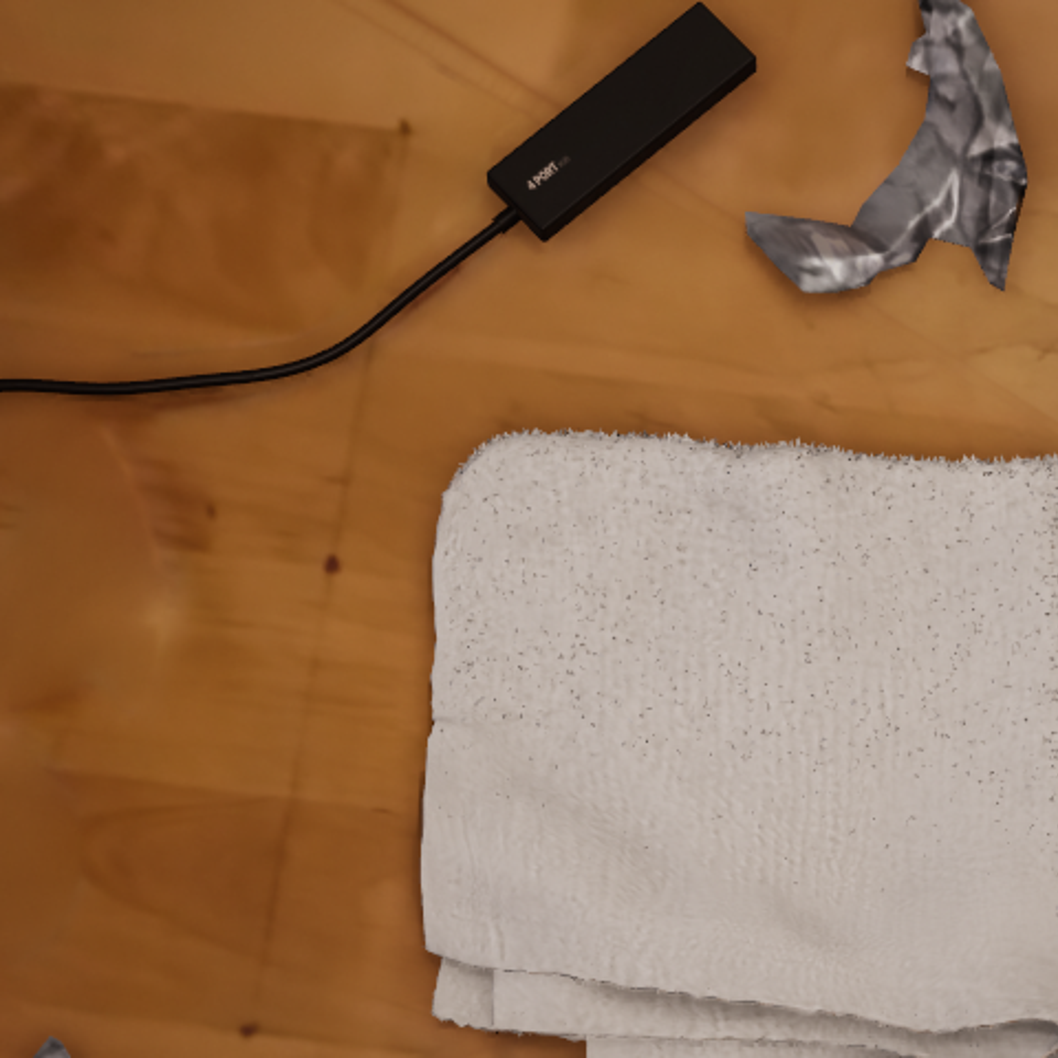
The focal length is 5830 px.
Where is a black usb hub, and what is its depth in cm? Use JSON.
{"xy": [640, 91], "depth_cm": 187.6}
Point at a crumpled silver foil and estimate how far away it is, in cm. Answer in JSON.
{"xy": [981, 201], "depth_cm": 186.7}
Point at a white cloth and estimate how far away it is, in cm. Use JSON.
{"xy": [948, 854], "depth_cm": 178.1}
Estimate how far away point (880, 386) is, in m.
1.850
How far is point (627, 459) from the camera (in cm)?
181.8
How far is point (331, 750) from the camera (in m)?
1.804
